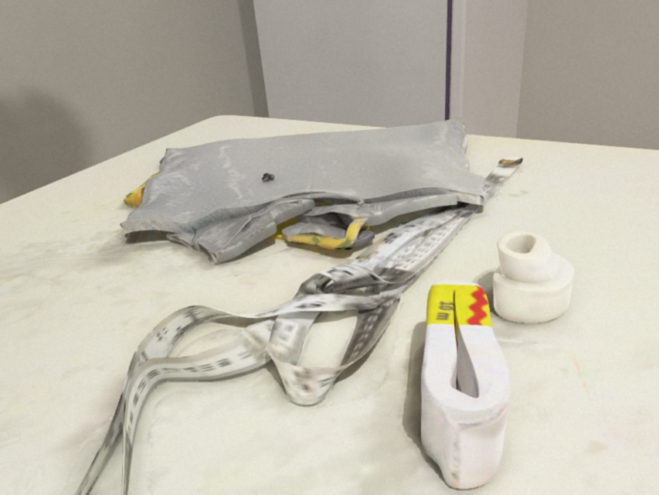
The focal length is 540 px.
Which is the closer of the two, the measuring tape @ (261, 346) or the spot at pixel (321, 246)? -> The measuring tape @ (261, 346).
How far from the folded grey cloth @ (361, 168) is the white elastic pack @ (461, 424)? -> Approx. 34.5 cm.
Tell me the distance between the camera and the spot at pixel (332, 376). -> Approx. 27.4 cm.
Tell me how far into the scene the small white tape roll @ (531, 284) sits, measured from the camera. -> Approx. 30.6 cm.
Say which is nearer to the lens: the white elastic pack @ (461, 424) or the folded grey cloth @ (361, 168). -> The white elastic pack.
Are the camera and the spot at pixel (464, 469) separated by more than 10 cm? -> Yes.
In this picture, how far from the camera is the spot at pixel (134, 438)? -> Approx. 26.1 cm.
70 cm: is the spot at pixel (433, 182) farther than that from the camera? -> No.
